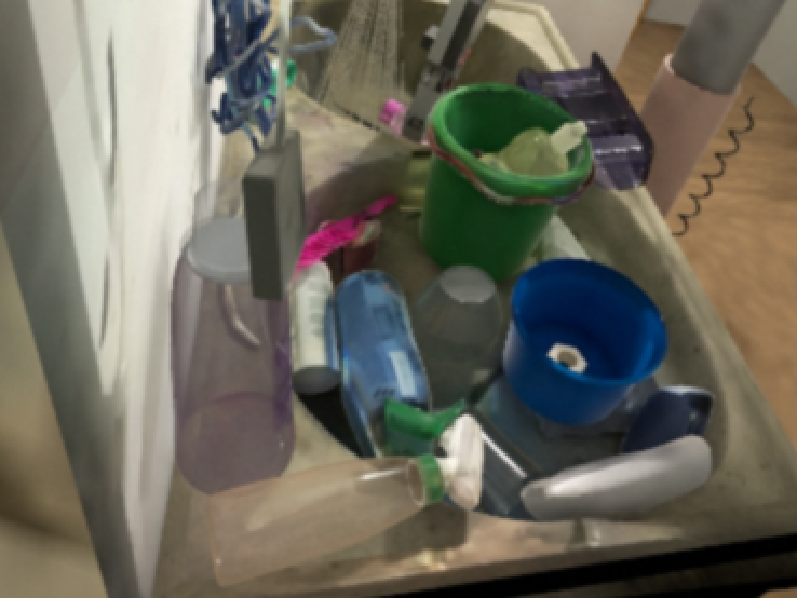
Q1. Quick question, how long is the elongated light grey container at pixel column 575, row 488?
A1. 171 mm

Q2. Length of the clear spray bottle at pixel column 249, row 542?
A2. 158 mm

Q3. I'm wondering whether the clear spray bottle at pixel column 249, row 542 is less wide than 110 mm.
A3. Yes

